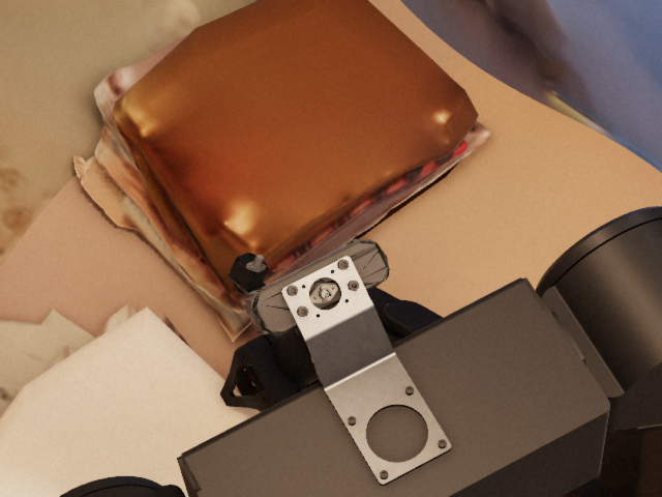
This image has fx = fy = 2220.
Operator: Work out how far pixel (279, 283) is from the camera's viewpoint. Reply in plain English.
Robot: Depth: 1.4 m.
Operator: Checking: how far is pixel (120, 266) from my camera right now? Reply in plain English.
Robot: 2.3 m.
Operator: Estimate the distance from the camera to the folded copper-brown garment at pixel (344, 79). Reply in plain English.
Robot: Estimated at 2.2 m.
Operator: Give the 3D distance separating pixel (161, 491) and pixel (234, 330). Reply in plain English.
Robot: About 0.8 m apart.
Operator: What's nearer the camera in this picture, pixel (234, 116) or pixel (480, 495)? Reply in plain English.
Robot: Going with pixel (480, 495).
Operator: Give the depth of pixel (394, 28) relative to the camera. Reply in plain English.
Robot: Around 2.3 m.
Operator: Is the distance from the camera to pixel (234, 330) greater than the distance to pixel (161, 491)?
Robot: Yes
